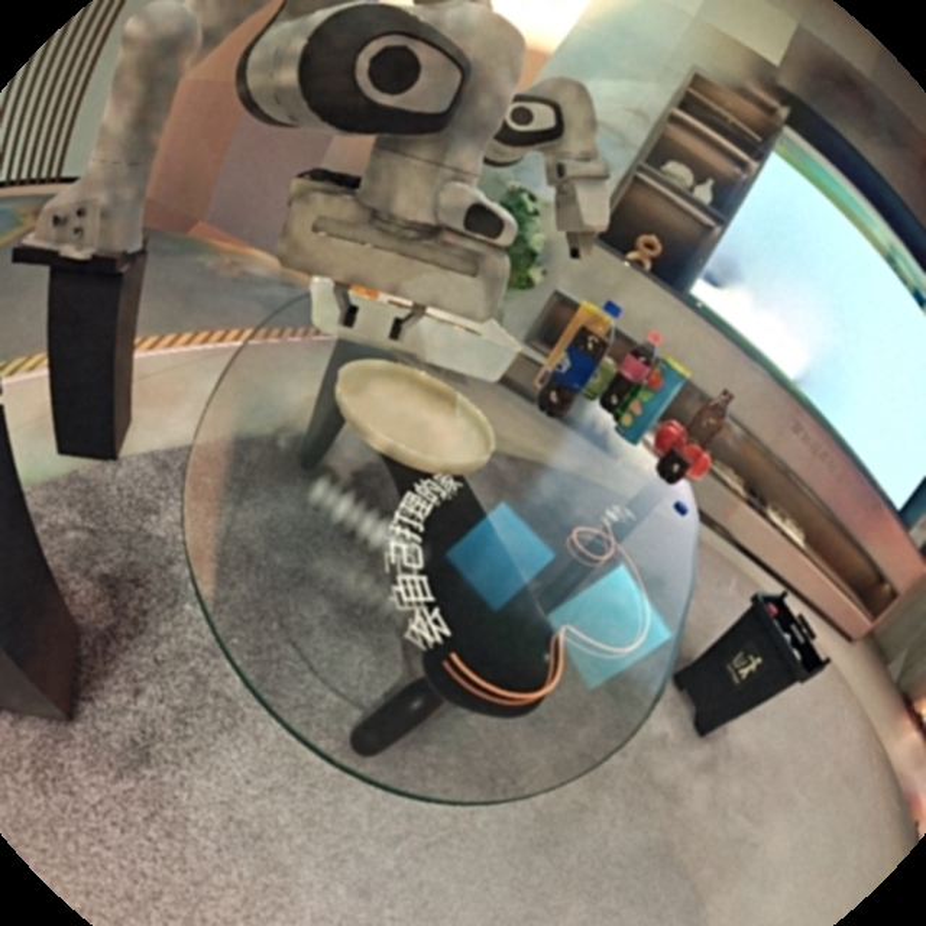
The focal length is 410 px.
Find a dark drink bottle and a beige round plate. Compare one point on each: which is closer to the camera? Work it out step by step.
Dark drink bottle: at (582, 369), depth ≈ 63.4 cm
Beige round plate: at (400, 424), depth ≈ 42.9 cm
Comparison: 42.9 < 63.4
Answer: beige round plate
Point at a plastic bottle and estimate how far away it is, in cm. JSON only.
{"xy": [696, 446], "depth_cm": 69.2}
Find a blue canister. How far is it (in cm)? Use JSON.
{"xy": [670, 376], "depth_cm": 74.9}
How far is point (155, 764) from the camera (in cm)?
29.7
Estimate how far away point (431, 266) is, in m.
0.307
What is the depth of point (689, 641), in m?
1.036
